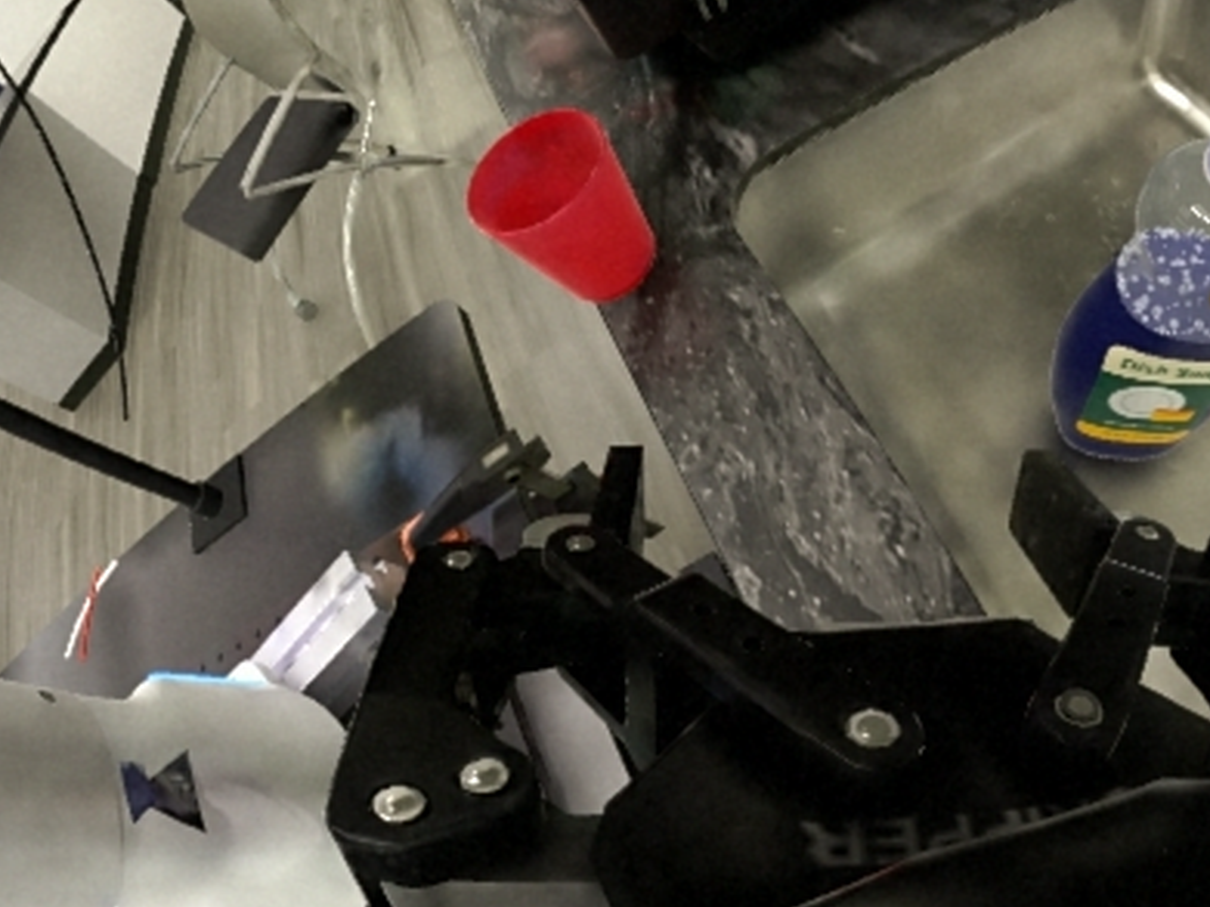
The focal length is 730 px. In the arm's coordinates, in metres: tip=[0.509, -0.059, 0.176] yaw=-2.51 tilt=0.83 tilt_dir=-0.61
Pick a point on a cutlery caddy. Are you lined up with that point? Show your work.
Cutlery caddy: pixel (645, 10)
Spot straight below the gripper: (881, 562)
Offset right in the image ≈ -0.091 m
Offset up in the image ≈ 0.299 m
Image right, in the arm's axes = (cos(yaw), sin(yaw)) = (cos(-2.51), sin(-2.51)) = (-0.807, -0.590)
Image up, in the arm's axes = (-sin(yaw), cos(yaw)) = (0.590, -0.807)
Move = offset right × image right + offset up × image up = -0.091 × (-0.807, -0.590) + 0.299 × (0.590, -0.807) = (0.250, -0.188) m
New position = tip + move = (0.509, -0.059) + (0.250, -0.188) = (0.759, -0.247) m
Distance to move = √(0.250² + (-0.188)²) = 0.313 m
Lined up (within 0.02 m)? 0.313 ≥ 0.02, so no
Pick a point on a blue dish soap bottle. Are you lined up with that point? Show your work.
Blue dish soap bottle: pixel (1177, 342)
Spot straight below the gripper: (881, 562)
Offset right in the image ≈ 0.141 m
Offset up in the image ≈ 0.074 m
Image right, in the arm's axes = (cos(yaw), sin(yaw)) = (cos(-2.51), sin(-2.51)) = (-0.807, -0.590)
Image up, in the arm's axes = (-sin(yaw), cos(yaw)) = (0.590, -0.807)
Move = offset right × image right + offset up × image up = 0.141 × (-0.807, -0.590) + 0.074 × (0.590, -0.807) = (-0.070, -0.143) m
New position = tip + move = (0.509, -0.059) + (-0.070, -0.143) = (0.439, -0.202) m
Distance to move = √((-0.070)² + (-0.143)²) = 0.159 m
Lined up (within 0.02 m)? 0.159 ≥ 0.02, so no
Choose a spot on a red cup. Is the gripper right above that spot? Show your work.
Red cup: pixel (601, 252)
Spot straight below the gripper: (881, 562)
Offset right in the image ≈ -0.117 m
Offset up in the image ≈ 0.149 m
Image right, in the arm's axes = (cos(yaw), sin(yaw)) = (cos(-2.51), sin(-2.51)) = (-0.807, -0.590)
Image up, in the arm's axes = (-sin(yaw), cos(yaw)) = (0.590, -0.807)
Move = offset right × image right + offset up × image up = -0.117 × (-0.807, -0.590) + 0.149 × (0.590, -0.807) = (0.182, -0.051) m
New position = tip + move = (0.509, -0.059) + (0.182, -0.051) = (0.691, -0.110) m
Distance to move = √(0.182² + (-0.051)²) = 0.189 m
Lined up (within 0.02 m)? 0.189 ≥ 0.02, so no
